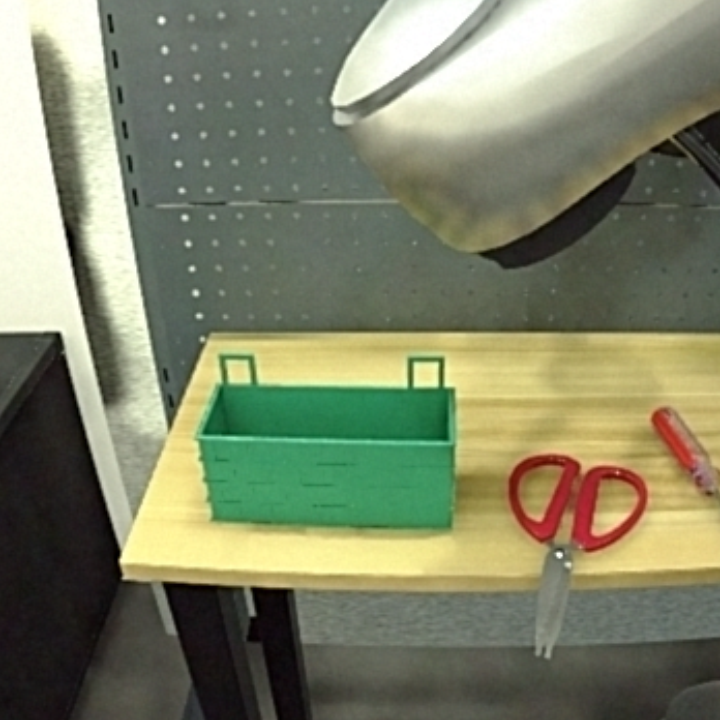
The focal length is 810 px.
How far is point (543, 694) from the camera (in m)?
1.048
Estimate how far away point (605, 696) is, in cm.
103.5
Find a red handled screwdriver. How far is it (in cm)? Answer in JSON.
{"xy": [663, 425], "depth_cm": 56.5}
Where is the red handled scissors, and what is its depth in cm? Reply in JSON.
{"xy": [586, 541], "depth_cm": 48.3}
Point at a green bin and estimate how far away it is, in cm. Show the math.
Location: (332, 452)
Endpoints: (194, 438), (457, 443)
Span in pixels = sqrt((457 - 194)^2 + (443 - 438)^2) = 263 px
Actual span: about 15.9 cm
Depth = focal length * actual span / span in pixels = 810 * 15.9 / 263 = 49.0 cm
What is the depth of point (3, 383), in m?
0.908
